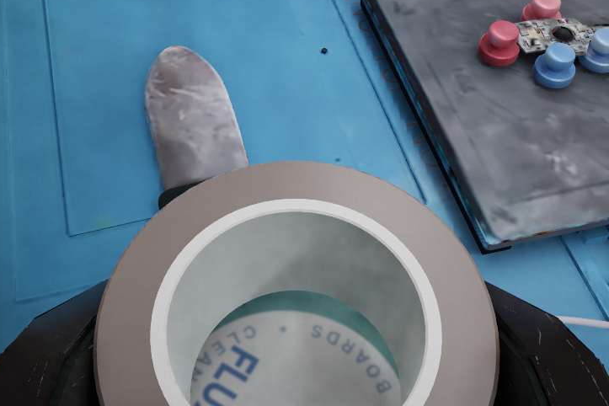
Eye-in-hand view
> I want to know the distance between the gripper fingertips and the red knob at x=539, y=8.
approx. 18.8cm
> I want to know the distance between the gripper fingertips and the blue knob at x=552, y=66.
approx. 16.8cm
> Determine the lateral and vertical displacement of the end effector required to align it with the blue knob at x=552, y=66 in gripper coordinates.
8.9cm right, 2.4cm down
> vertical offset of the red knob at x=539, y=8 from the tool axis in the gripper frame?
1.1cm down
